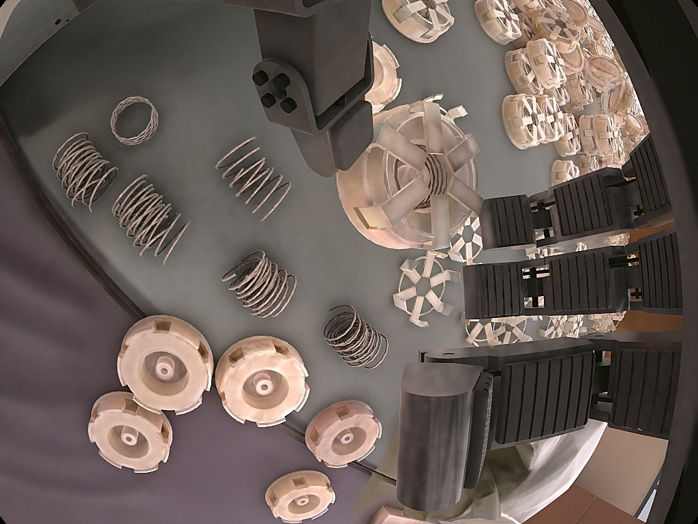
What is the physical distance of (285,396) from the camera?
0.184 meters

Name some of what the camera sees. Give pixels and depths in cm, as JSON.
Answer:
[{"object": "spring", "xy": [74, 166], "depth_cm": 10.1}]

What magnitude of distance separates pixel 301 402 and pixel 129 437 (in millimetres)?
129

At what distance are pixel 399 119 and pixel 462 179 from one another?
41mm

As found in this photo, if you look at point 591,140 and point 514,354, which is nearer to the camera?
point 514,354

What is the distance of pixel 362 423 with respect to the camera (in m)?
0.216

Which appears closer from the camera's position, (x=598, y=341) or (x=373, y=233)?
(x=598, y=341)

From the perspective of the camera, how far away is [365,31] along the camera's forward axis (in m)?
0.061

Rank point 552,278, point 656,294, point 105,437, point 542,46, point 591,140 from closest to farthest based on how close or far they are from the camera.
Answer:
point 656,294 → point 552,278 → point 105,437 → point 542,46 → point 591,140

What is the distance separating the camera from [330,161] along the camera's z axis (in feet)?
0.292

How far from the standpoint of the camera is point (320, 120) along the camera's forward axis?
0.249 ft

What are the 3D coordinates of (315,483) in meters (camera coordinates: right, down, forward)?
(-0.029, 0.193, 0.208)

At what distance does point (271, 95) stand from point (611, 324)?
0.673 m

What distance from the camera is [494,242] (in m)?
0.120

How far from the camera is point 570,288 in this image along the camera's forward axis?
0.304 feet

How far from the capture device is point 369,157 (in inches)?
4.12

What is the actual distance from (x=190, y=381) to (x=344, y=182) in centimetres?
14.6

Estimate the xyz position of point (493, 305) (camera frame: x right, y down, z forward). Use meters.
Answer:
(0.058, 0.017, 0.109)
